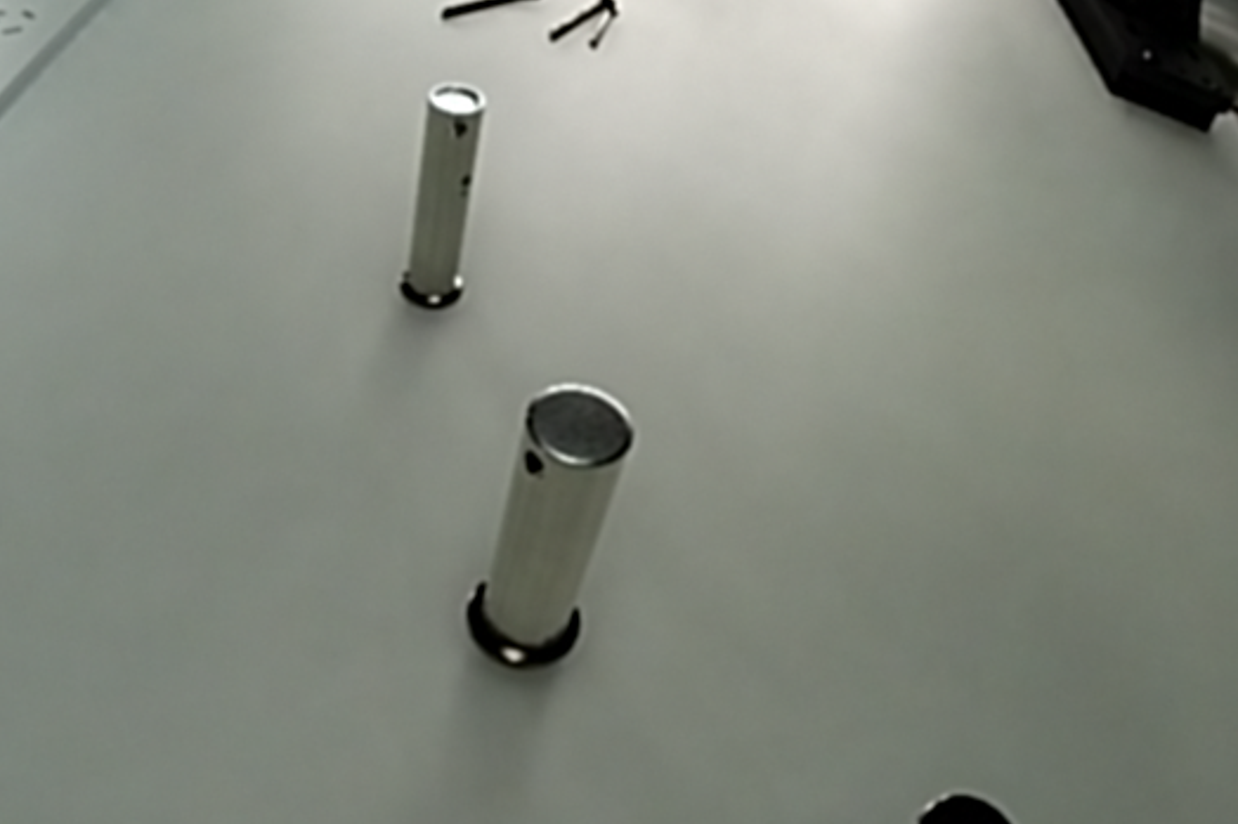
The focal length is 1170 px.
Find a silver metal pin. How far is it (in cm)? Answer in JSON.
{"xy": [551, 511], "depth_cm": 21.4}
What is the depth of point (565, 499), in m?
0.211
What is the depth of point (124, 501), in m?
0.268
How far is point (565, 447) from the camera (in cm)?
20.5
